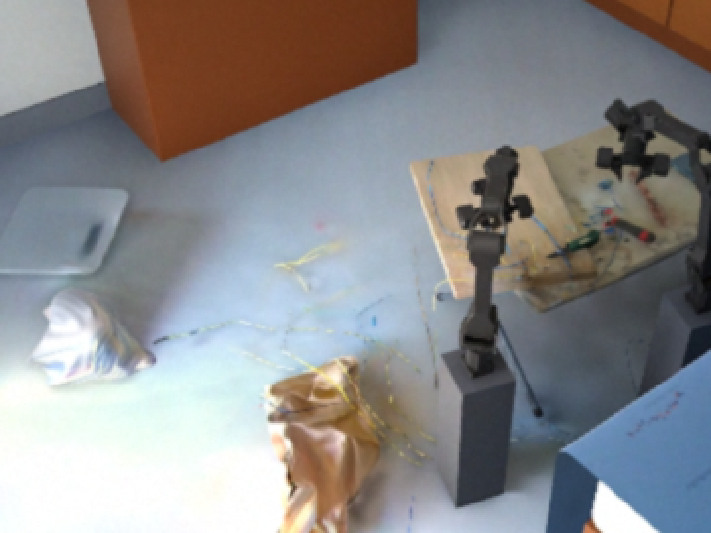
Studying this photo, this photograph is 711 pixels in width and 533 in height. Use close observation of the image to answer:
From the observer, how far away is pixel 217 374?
3038 millimetres

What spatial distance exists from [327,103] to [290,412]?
1724 mm

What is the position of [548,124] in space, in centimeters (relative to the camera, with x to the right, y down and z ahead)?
(76.4, -56.2, 392.6)

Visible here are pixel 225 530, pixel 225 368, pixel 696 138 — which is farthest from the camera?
pixel 225 368

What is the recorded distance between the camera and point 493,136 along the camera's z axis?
3880 mm

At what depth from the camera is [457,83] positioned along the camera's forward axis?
416.3cm

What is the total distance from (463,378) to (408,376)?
641 mm

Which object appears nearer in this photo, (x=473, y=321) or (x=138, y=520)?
(x=473, y=321)

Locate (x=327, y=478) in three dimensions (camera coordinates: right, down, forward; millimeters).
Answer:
(-71, 550, 2590)

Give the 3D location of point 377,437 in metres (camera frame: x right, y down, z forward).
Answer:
(0.062, 0.487, 2.838)

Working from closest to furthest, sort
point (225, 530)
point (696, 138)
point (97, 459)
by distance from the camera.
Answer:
1. point (696, 138)
2. point (225, 530)
3. point (97, 459)

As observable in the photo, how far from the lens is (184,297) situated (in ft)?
10.781

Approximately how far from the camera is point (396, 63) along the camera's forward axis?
166.17 inches

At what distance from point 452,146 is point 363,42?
1.954ft

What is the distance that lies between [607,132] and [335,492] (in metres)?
1.423

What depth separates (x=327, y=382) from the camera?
286.9 centimetres

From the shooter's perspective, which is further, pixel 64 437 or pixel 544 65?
pixel 544 65

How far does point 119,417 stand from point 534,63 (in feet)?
7.745

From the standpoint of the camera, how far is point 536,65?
13.928 feet

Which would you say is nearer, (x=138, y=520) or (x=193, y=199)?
(x=138, y=520)

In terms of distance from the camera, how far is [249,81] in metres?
3.839

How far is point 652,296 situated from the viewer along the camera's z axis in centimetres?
320.7

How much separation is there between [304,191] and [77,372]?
111.2cm
